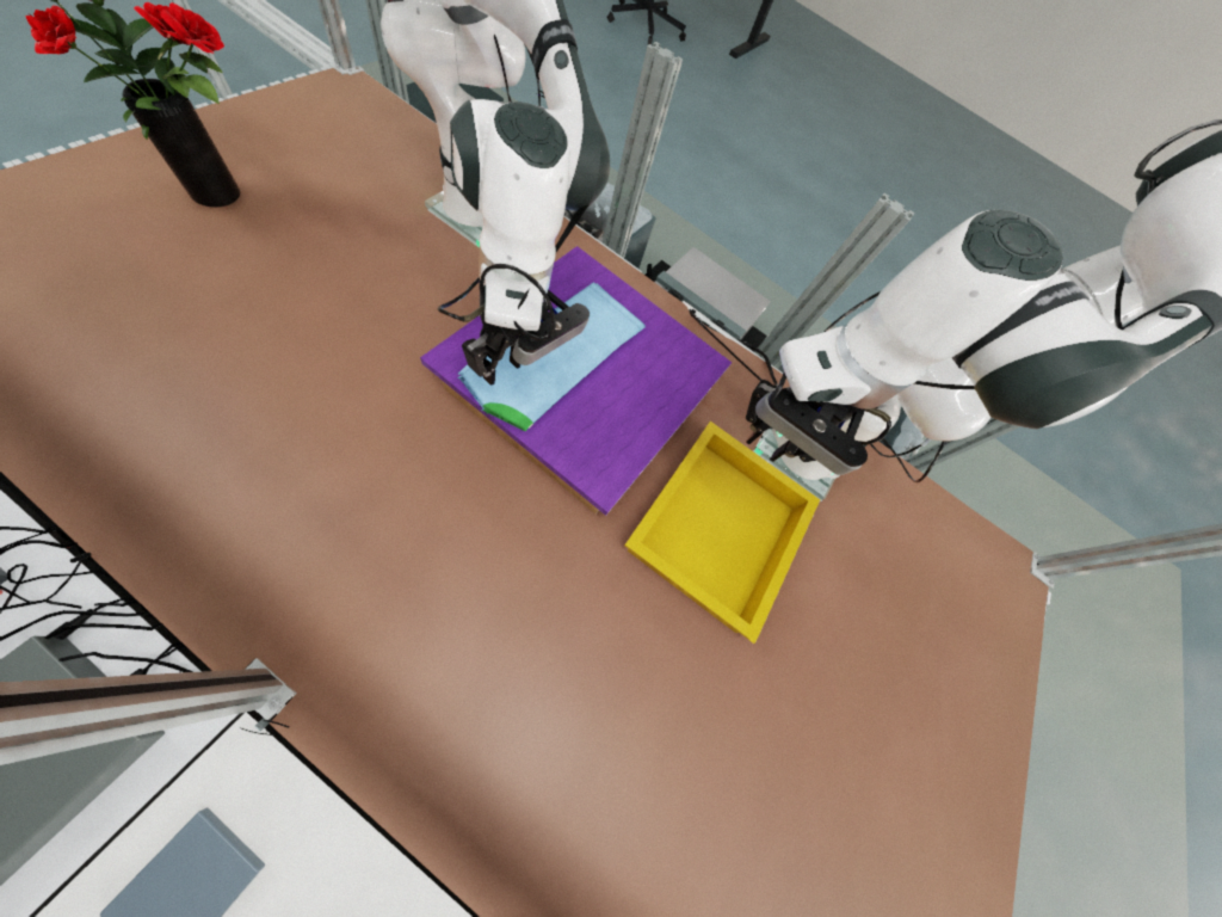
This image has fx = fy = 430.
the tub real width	0.290 meters
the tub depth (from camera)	0.884 meters
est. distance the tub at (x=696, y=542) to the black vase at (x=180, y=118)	1.306 meters
